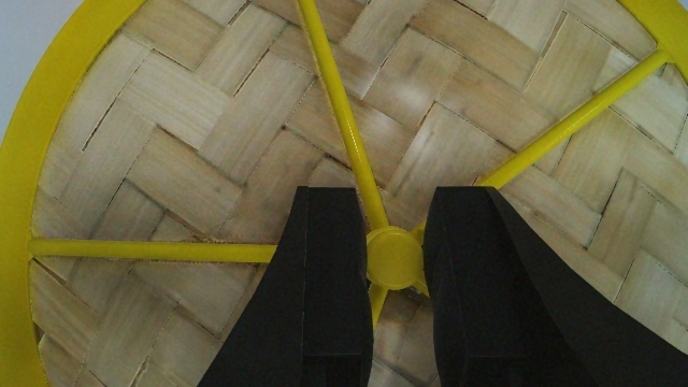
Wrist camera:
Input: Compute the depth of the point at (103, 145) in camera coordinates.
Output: 5.6 inches
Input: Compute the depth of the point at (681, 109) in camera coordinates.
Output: 5.8 inches
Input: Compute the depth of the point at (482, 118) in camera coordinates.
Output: 5.2 inches
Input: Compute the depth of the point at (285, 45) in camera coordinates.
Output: 5.5 inches
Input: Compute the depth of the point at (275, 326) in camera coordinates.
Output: 3.2 inches
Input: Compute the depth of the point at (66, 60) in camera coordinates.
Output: 5.9 inches
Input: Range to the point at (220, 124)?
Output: 5.4 inches
